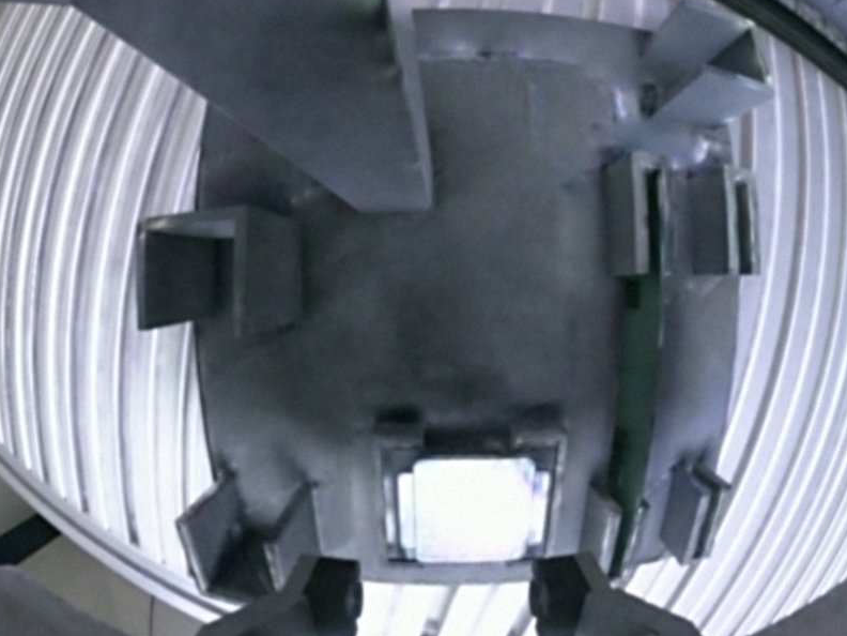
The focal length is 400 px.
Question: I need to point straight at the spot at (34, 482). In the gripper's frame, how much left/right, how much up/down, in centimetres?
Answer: It's 26.1cm to the left and 5.0cm down in the gripper's frame.

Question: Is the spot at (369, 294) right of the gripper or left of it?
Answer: Left.

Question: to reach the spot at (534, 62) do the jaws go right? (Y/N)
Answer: Y.

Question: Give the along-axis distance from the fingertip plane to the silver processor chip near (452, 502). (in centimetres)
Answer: About 3.3cm along the axis.

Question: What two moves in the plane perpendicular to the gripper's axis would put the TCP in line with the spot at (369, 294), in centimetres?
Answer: In the gripper frame, pointing the fingers straight at the spot at (369, 294) calls for a shift of 2.4cm to the left and 7.0cm up.

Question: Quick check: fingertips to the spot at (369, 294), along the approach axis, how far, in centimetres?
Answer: That'd be 4.6cm.

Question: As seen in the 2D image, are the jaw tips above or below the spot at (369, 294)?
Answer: The jaw tips appear below the spot at (369, 294) in the 2D image.

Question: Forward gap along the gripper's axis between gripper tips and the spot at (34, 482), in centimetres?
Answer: About 5.5cm along the axis.

